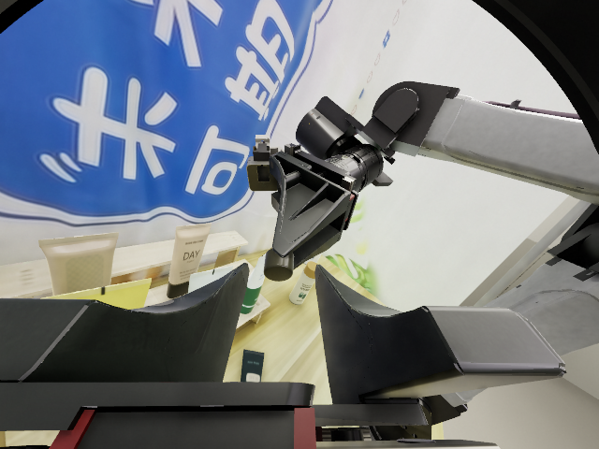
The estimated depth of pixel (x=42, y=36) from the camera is 16.2 cm.
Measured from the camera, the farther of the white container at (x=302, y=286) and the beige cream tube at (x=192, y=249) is the white container.
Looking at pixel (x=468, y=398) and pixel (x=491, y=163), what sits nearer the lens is pixel (x=491, y=163).
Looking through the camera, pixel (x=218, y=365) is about 9.5 cm away.
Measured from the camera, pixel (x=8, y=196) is 19.5 cm away.
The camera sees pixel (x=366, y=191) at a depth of 66.1 cm.
